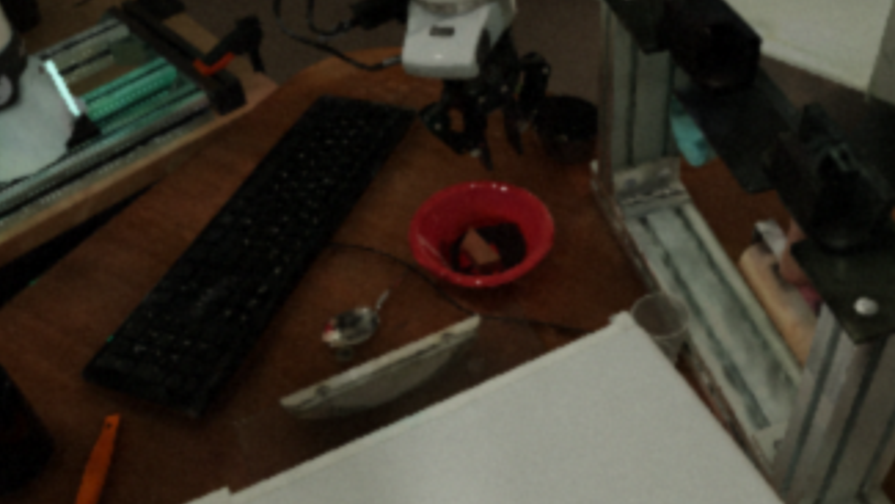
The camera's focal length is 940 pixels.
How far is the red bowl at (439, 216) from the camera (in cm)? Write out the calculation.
Actual size ≈ 14.5 cm
Edges: (408, 235), (552, 235)
Size in pixels = 552 − 408 = 144 px
Distance = focal length × actual size / size in pixels = 940 × 14.5 / 144 = 94.7 cm
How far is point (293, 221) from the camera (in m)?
1.00
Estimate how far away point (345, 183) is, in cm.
104.2
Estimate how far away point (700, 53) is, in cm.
72.8
